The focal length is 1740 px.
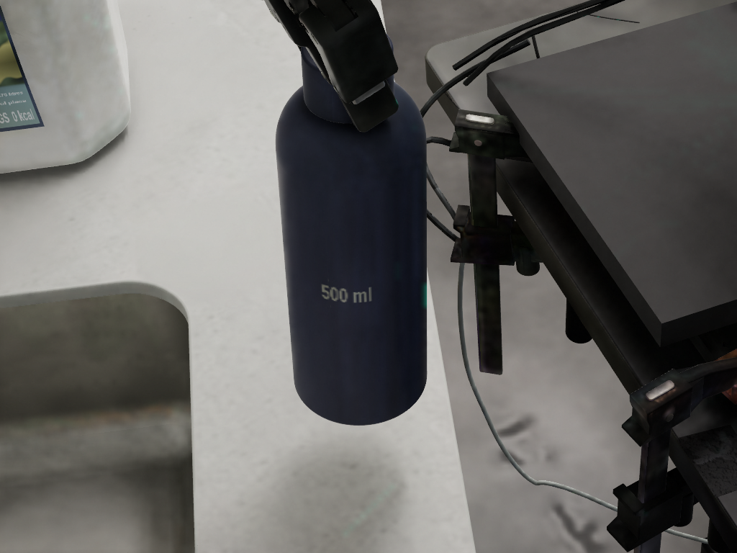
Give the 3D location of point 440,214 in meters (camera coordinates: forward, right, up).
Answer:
(2.427, 0.100, 0.086)

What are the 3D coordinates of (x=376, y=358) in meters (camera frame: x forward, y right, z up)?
(0.884, 0.004, -0.042)

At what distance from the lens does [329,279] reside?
846 mm

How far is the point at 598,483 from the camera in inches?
81.39

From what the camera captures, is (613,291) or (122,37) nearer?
(613,291)

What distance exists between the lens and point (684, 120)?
3.759 feet

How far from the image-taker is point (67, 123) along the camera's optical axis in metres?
1.148

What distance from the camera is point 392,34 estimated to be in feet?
8.980

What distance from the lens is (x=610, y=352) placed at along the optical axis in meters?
1.093

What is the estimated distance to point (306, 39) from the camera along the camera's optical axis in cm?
74.4

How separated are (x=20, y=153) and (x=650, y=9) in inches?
19.29

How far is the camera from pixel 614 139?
3.731ft

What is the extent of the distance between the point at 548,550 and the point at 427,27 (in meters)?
1.031

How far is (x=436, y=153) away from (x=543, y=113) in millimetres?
1363

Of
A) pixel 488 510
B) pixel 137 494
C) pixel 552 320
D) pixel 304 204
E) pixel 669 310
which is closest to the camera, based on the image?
pixel 304 204

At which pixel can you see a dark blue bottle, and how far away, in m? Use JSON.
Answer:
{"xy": [358, 194], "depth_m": 0.807}

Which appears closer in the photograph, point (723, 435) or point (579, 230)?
point (723, 435)

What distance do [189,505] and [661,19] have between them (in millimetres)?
510
